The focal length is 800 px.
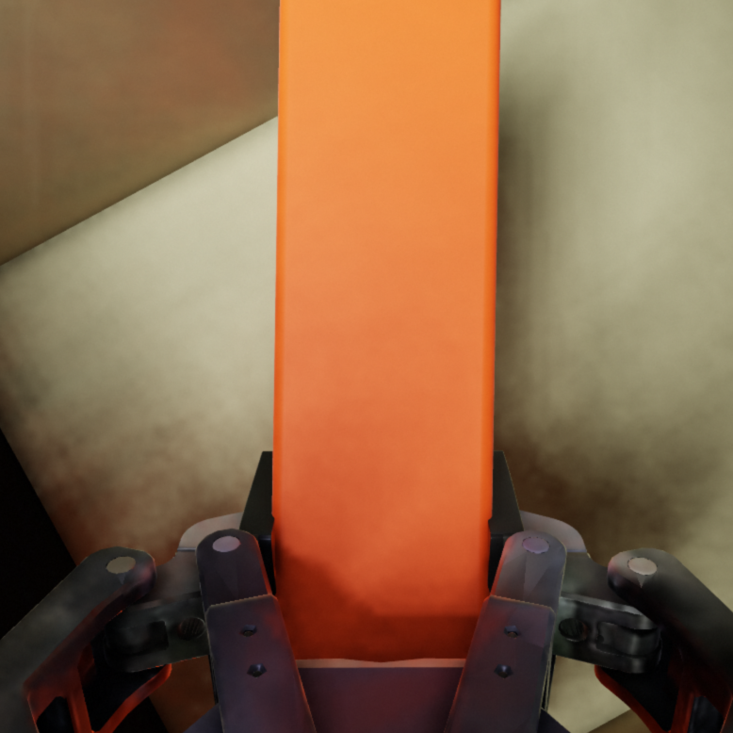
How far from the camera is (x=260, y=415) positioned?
0.377 metres

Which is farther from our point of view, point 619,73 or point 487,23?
point 619,73

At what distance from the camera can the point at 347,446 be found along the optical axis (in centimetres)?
16.3

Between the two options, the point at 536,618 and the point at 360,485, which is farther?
the point at 360,485

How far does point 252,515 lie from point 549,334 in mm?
243

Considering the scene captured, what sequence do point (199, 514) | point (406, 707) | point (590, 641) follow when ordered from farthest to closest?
point (199, 514) > point (590, 641) > point (406, 707)

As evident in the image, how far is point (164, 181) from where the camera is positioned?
381mm

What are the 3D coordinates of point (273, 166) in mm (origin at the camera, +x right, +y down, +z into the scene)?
(-44, -94, 381)

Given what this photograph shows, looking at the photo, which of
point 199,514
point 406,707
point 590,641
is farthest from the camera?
point 199,514

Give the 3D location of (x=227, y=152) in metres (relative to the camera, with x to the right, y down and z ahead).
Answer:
(-0.065, -0.101, 0.381)

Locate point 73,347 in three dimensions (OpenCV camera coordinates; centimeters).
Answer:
(-13.8, -0.9, 37.9)

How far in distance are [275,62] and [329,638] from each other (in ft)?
0.806

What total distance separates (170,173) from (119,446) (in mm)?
130

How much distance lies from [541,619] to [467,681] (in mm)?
19

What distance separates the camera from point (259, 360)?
378mm

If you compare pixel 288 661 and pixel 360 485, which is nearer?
pixel 288 661

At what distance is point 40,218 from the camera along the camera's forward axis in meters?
0.354

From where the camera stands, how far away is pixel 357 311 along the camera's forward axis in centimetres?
16.4

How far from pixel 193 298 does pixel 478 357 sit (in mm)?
242

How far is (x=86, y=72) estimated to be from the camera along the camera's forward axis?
0.871ft

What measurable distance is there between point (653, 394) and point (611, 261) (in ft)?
0.217

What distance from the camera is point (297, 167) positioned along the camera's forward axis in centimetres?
16.6

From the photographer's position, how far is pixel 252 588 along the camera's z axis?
0.139 meters
